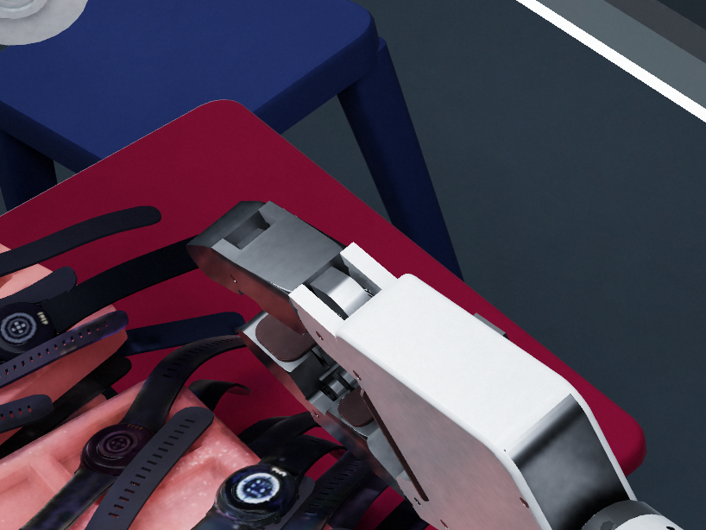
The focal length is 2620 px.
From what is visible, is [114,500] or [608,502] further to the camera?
[114,500]

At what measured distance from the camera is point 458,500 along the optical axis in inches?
42.18

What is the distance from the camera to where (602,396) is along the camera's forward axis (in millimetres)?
1652

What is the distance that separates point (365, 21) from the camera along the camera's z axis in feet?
7.899

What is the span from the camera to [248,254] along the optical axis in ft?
3.729

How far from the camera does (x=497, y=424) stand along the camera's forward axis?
3.188ft

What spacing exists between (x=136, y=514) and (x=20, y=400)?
0.629 ft

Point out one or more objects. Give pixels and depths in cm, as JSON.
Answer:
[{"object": "dark smartwatch", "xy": [171, 443], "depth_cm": 137.3}, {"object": "black watch", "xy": [110, 446], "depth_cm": 138.5}]

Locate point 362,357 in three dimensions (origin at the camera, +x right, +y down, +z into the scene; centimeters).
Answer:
(0.4, 3.7, 104.1)

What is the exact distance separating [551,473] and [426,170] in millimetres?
1553

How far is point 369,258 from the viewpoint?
1.086 meters

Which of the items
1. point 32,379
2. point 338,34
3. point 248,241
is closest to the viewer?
point 248,241

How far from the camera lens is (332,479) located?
1341 millimetres

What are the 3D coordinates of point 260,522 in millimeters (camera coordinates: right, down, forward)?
(-47, 129, 1315)

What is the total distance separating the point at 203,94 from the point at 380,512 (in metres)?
0.830

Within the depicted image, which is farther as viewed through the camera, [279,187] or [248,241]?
[279,187]

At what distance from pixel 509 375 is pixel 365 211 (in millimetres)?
859

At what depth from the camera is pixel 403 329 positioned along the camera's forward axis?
1.033 metres
